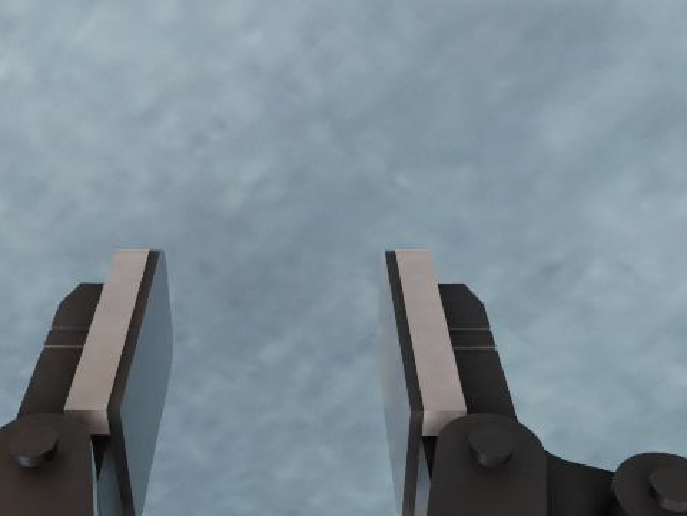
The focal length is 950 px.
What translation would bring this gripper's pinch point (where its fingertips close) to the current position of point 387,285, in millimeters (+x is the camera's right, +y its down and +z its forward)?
(17, -6, -6)

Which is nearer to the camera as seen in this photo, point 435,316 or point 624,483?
point 624,483

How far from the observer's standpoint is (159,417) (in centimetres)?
13.9

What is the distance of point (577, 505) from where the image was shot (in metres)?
0.106

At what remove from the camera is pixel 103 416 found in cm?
11.1

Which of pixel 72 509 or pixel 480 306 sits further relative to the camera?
pixel 480 306

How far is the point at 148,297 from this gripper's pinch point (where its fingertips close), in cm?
2.2

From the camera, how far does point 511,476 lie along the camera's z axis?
0.102 meters

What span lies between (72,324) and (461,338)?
5.3 centimetres

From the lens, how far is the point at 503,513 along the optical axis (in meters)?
0.098

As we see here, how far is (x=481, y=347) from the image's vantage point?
0.129 meters

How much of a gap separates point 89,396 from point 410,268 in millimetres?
49

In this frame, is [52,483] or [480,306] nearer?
[52,483]

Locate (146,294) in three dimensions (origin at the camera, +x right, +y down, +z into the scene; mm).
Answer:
(-27, 5, 129)

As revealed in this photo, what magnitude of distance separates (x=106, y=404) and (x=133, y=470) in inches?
0.50

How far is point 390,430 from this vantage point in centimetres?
13.5

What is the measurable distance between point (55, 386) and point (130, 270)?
22 mm

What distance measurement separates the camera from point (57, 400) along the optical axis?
0.117 metres

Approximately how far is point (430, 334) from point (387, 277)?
15mm

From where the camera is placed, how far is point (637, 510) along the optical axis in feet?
0.325

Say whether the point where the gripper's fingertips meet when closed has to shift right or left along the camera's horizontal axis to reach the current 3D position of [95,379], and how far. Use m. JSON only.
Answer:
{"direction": "left", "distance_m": 0.020}

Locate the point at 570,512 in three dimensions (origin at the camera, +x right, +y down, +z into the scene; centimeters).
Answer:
(2.5, 2.8, 10.5)

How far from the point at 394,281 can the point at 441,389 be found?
0.074 ft

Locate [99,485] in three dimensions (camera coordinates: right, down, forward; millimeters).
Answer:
(-28, 26, 107)
